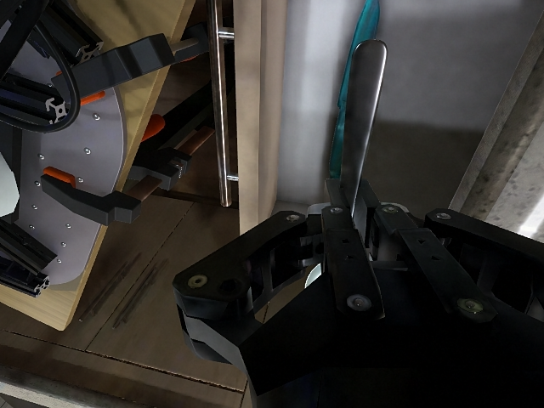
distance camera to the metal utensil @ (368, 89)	121 millimeters
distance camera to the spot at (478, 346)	69 millimeters
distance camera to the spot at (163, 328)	806 millimeters
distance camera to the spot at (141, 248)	1036 millimeters
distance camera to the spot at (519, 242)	99 millimeters
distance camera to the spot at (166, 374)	714 millimeters
